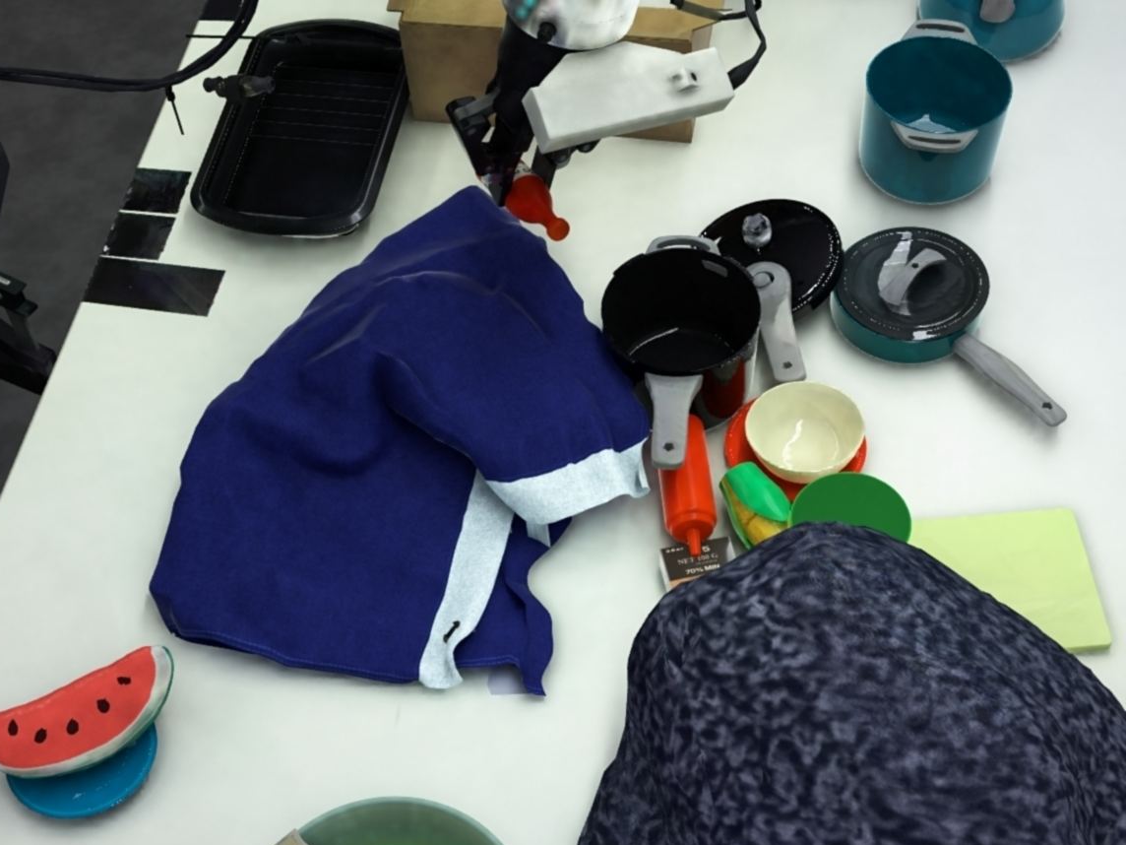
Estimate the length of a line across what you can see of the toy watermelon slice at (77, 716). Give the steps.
Actual size ≈ 5.3 cm
Opposite edges: (64, 686), (98, 763)
Size in the image = √((98 − 64)² + (763 − 686)²) = 84 px
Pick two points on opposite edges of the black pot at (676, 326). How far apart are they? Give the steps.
Actual size ≈ 14.2 cm
Opposite edges: (651, 241), (723, 422)
Size in the image = √((723 − 651)² + (422 − 241)²) = 195 px
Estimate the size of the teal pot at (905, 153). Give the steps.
Actual size ≈ 15.0 cm
Opposite edges: (909, 201), (954, 21)
Size in the image = √((954 − 909)² + (201 − 21)²) = 186 px
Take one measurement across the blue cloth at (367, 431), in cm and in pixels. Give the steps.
Actual size ≈ 25.6 cm
Opposite edges: (246, 370), (563, 531)
Size in the image = √((563 − 246)² + (531 − 370)²) = 356 px
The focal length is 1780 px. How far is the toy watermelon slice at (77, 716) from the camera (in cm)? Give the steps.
Distance = focal length × actual size / size in the image = 1780 × 5.3 / 84 = 112.3 cm
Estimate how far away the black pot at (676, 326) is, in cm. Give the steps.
Distance = focal length × actual size / size in the image = 1780 × 14.2 / 195 = 129.6 cm
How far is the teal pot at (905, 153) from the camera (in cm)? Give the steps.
Distance = focal length × actual size / size in the image = 1780 × 15.0 / 186 = 143.5 cm
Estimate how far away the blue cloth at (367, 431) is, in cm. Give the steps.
Distance = focal length × actual size / size in the image = 1780 × 25.6 / 356 = 128.0 cm
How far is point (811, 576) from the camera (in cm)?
99.6
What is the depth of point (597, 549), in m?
1.24
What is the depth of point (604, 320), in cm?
127.3
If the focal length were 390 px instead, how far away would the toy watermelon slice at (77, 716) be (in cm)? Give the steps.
Distance = focal length × actual size / size in the image = 390 × 5.3 / 84 = 24.6 cm
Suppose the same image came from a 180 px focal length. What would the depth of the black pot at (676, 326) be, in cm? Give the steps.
Distance = focal length × actual size / size in the image = 180 × 14.2 / 195 = 13.1 cm
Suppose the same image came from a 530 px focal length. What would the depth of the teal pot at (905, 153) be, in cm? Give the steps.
Distance = focal length × actual size / size in the image = 530 × 15.0 / 186 = 42.7 cm
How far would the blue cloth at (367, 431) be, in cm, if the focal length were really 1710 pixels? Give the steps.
Distance = focal length × actual size / size in the image = 1710 × 25.6 / 356 = 123.0 cm
